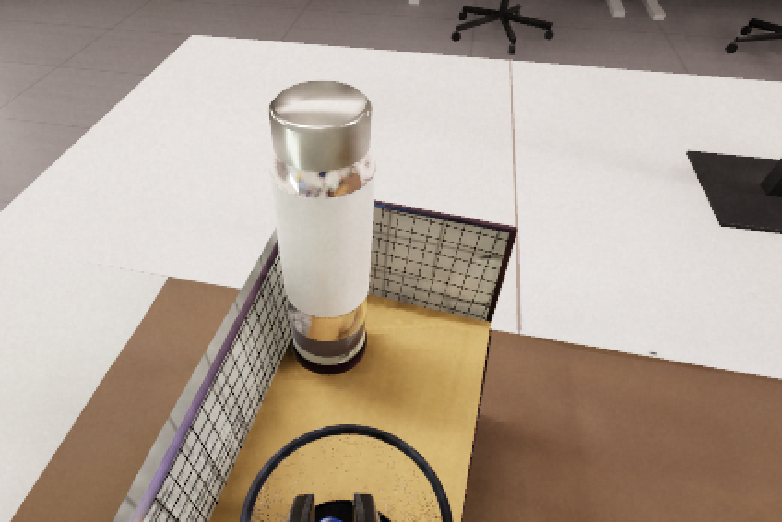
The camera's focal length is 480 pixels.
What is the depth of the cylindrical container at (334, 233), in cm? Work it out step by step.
Real size: about 5.5 cm
Opposite edges: (277, 227), (372, 227)
Size in the image = 372 - 277 = 95 px
Depth = focal length * real size / size in the image = 480 * 5.5 / 95 = 27.8 cm
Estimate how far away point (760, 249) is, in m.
0.68
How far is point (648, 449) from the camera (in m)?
0.48
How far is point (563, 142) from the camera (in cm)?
86.6
